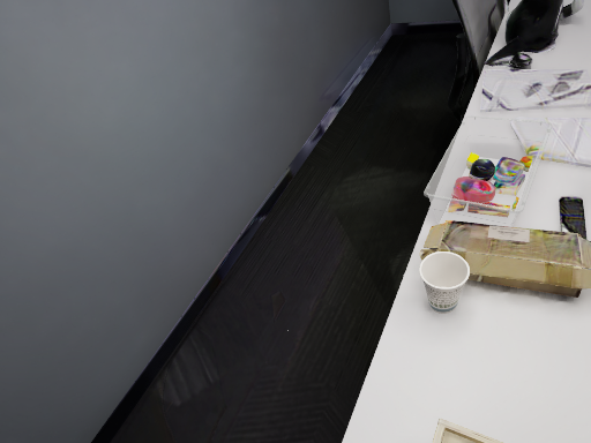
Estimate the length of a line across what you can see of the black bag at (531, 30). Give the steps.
Actual size: about 20.2 cm
Edges: (507, 14), (555, 46)
Apparent size = sqrt((555 - 507)^2 + (46 - 14)^2) = 58 px
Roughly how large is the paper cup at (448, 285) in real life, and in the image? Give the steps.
Actual size: about 11.8 cm
Edges: (438, 251), (455, 306)
Apparent size = sqrt((455 - 438)^2 + (306 - 251)^2) = 58 px
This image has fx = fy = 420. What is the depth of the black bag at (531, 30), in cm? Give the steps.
Depth = focal length * actual size / apparent size = 420 * 20.2 / 58 = 146.3 cm
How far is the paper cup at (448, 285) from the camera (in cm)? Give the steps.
Depth = focal length * actual size / apparent size = 420 * 11.8 / 58 = 85.4 cm
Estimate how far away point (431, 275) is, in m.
0.846
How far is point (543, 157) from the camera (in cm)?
107.7
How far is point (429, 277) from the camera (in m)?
0.847
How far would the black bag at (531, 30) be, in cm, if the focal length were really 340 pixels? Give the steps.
Depth = focal length * actual size / apparent size = 340 * 20.2 / 58 = 118.4 cm
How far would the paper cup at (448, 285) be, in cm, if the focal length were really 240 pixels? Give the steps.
Depth = focal length * actual size / apparent size = 240 * 11.8 / 58 = 48.8 cm
